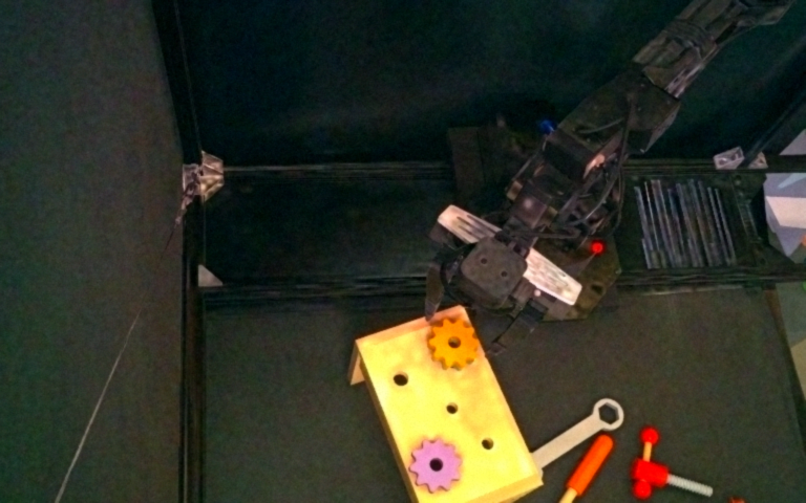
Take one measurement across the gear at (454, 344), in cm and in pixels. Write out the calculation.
Physical span ≈ 5.3 cm
Edges: (432, 329), (474, 358)
Span in pixels = sqrt((474 - 432)^2 + (358 - 329)^2) = 51 px
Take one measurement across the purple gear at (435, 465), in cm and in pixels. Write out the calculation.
Physical span ≈ 5.5 cm
Edges: (416, 485), (455, 446)
Span in pixels = sqrt((455 - 416)^2 + (485 - 446)^2) = 55 px
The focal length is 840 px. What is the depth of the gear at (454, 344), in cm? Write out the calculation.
Distance from the camera = focal length * physical span / span in pixels = 840 * 5.3 / 51 = 87.3 cm
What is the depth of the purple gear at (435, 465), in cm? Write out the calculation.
Distance from the camera = focal length * physical span / span in pixels = 840 * 5.5 / 55 = 84.0 cm
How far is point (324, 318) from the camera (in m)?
1.03
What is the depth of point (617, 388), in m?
1.03
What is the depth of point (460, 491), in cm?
83.0
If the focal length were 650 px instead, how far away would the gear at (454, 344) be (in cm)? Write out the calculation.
Distance from the camera = focal length * physical span / span in pixels = 650 * 5.3 / 51 = 67.5 cm
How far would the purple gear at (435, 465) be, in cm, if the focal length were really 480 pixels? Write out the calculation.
Distance from the camera = focal length * physical span / span in pixels = 480 * 5.5 / 55 = 48.0 cm
